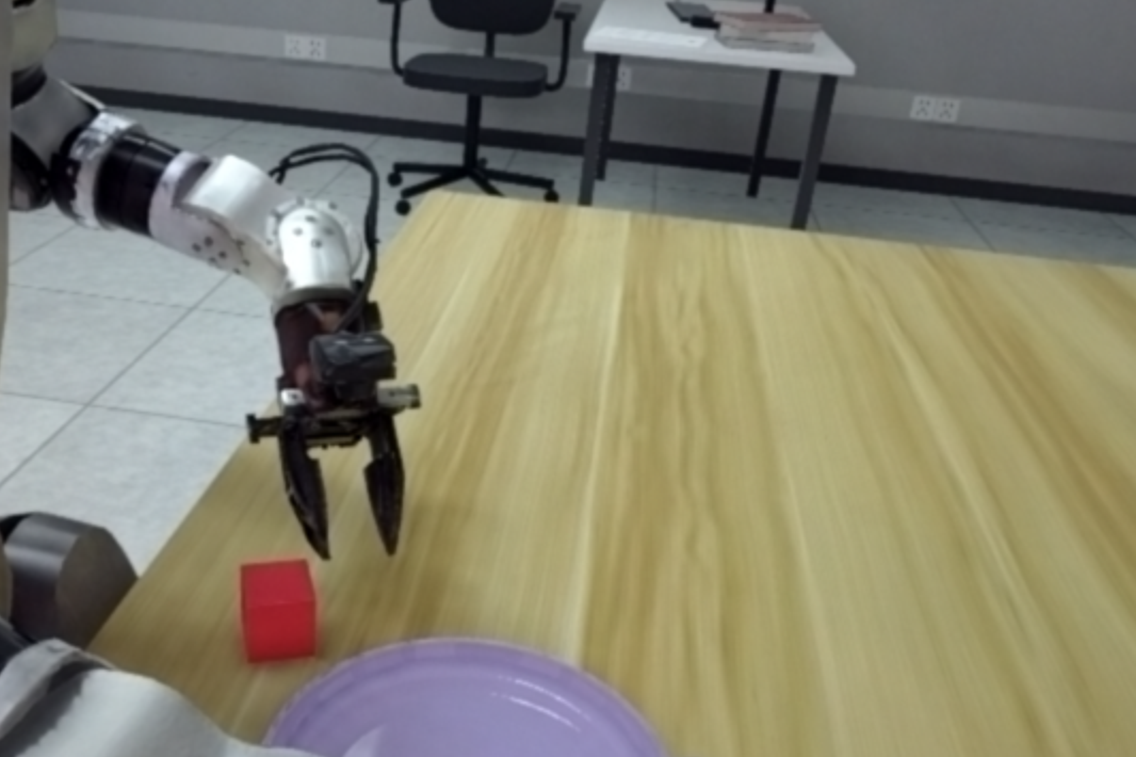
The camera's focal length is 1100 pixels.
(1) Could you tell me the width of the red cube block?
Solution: 4.1 centimetres
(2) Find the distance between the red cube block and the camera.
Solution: 60.0 centimetres
